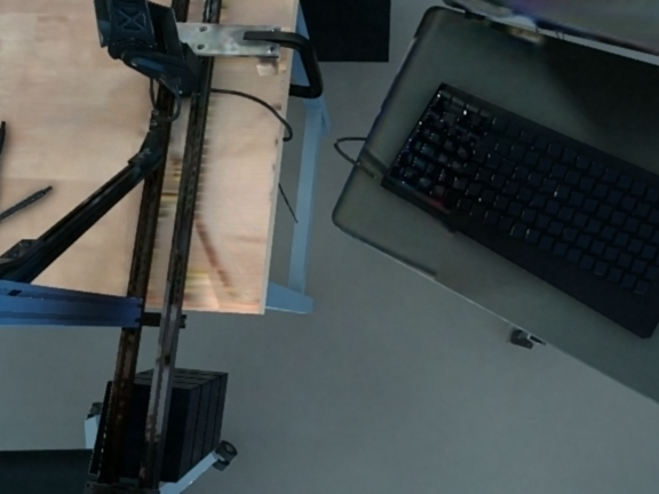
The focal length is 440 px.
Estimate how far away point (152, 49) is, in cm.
54.9
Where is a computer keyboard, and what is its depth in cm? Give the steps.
Location: (486, 188)
Endpoints: (513, 263), (577, 140)
Apparent size = sqrt((577 - 513)^2 + (263 - 140)^2) = 139 px
Real size ≈ 17.9 cm
Depth = focal length * real size / apparent size = 440 * 17.9 / 139 = 56.7 cm
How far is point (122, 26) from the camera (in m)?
0.51
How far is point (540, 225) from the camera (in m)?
0.53
